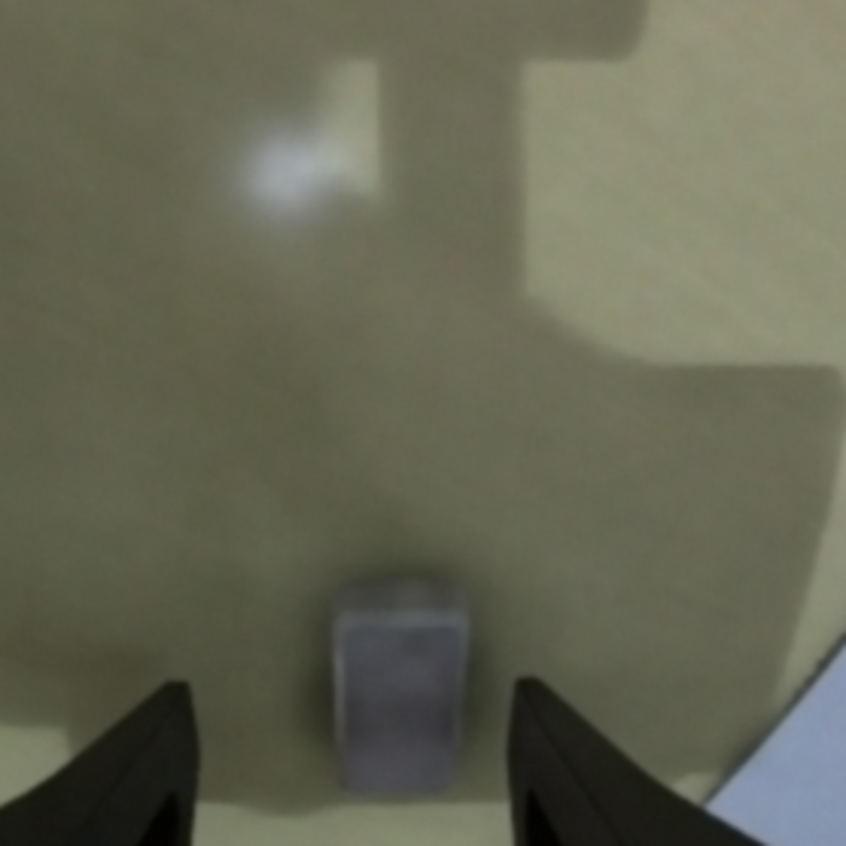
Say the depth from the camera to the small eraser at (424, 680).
It's roughly 0.105 m from the lens.
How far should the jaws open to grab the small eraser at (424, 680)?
Something like 0.017 m.
